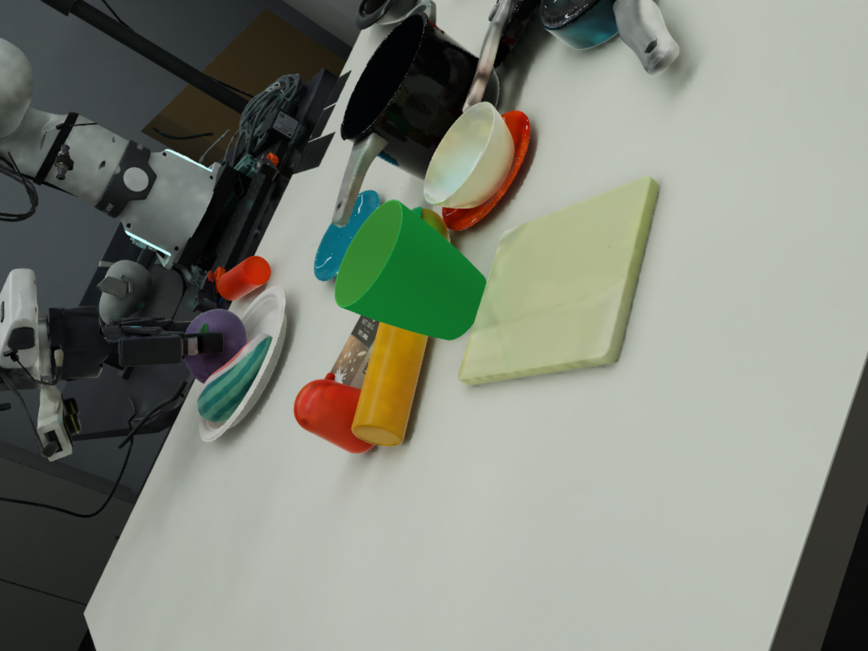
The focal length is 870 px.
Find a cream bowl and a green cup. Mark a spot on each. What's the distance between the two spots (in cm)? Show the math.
Cream bowl: pixel (462, 169), depth ≈ 65.7 cm
Green cup: pixel (424, 296), depth ≈ 54.0 cm
Offset across the image ≈ 10.4 cm
Depth offset = 65.7 − 54.0 = 11.7 cm
Total distance = √(offset across the image² + depth offset²) = √(10.4² + 11.7²) = 15.7 cm
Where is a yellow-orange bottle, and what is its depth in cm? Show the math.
Pixel: (392, 393)
Edge pixels: (364, 379), (414, 393)
Size in the image = √((414 − 364)² + (393 − 379)²) = 52 px
Physical size ≈ 3.5 cm
Depth = focal length × physical size ÷ size in the image = 870 × 3.5 ÷ 52 = 58.6 cm
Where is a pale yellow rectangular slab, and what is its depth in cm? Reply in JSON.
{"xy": [532, 283], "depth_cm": 51.6}
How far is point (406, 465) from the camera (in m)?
0.562
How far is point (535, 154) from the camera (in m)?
0.605
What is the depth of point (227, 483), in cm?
83.2
